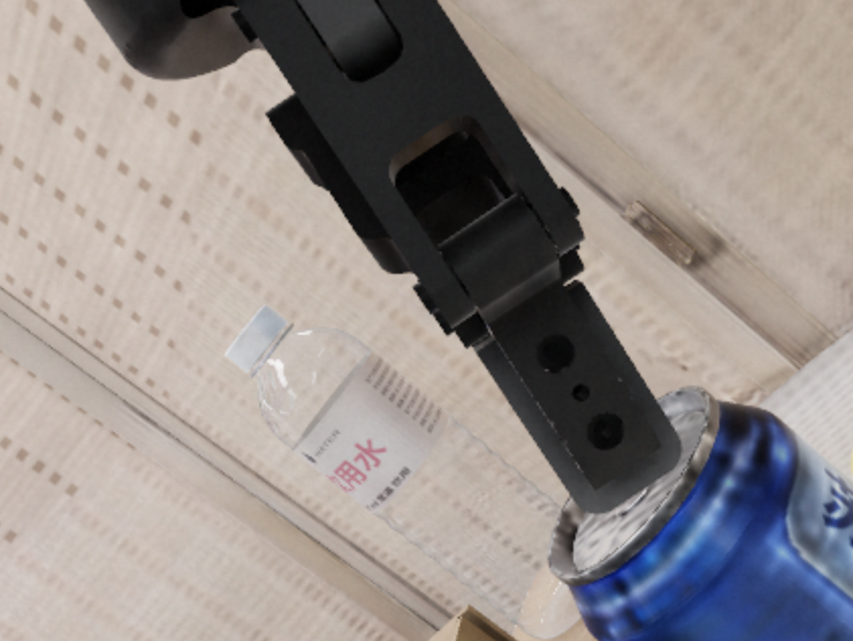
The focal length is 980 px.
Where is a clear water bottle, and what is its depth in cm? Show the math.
Pixel: (434, 453)
Edge pixels: (389, 525), (467, 428)
Size in pixels = √((467 - 389)² + (525 - 428)²) = 124 px
Physical size ≈ 5.8 cm
Distance = focal length × physical size / size in pixels = 980 × 5.8 / 124 = 45.8 cm
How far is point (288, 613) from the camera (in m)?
0.900
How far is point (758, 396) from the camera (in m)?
0.575
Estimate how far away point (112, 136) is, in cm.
63.3
